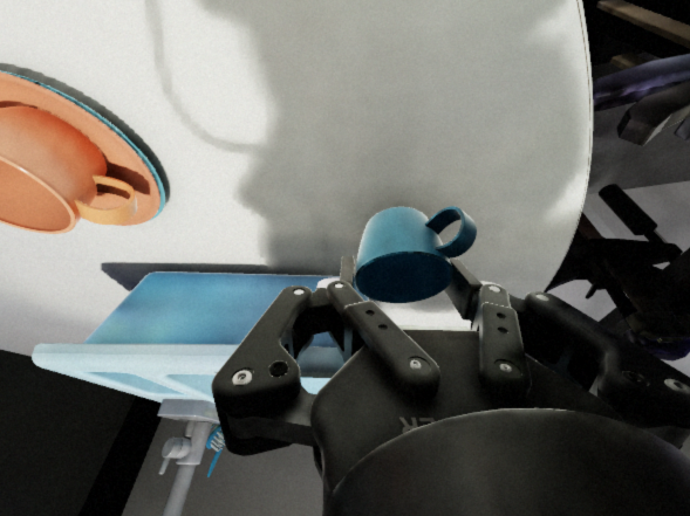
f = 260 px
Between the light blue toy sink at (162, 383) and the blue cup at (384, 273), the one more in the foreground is the blue cup.
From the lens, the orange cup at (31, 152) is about 12 cm away.
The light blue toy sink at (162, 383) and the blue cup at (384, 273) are 21 cm apart.
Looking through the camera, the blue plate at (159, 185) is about 17 cm away.
